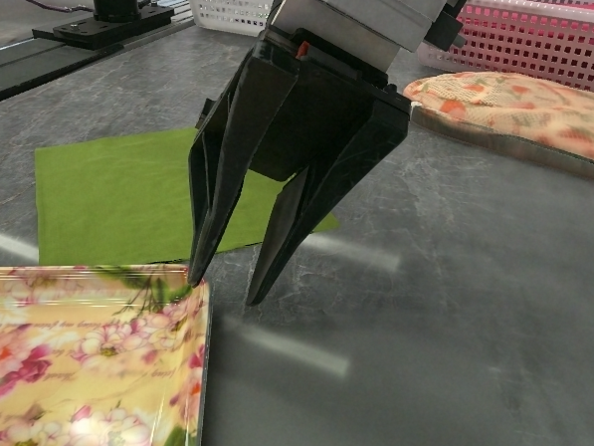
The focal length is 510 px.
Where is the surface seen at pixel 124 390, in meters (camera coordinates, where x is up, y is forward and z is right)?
(-0.081, 0.245, -0.083)

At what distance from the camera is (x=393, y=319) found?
0.298 m

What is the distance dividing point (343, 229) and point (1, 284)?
0.723ft

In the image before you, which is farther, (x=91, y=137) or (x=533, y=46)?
(x=533, y=46)

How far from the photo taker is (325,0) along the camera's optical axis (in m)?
0.173

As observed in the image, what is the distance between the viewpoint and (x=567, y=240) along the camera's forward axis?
369 mm

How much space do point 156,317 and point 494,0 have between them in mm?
506

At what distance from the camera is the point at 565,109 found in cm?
49.4

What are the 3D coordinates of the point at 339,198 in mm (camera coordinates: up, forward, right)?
(12, 256, 22)

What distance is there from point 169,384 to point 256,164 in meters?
0.131

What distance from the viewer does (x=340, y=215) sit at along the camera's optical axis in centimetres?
38.4

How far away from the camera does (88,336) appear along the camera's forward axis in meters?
0.271

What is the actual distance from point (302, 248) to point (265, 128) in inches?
5.24

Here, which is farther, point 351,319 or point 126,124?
point 126,124

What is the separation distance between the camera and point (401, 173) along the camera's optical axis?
440 millimetres

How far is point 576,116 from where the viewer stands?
48.1 centimetres

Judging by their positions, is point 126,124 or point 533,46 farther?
point 533,46
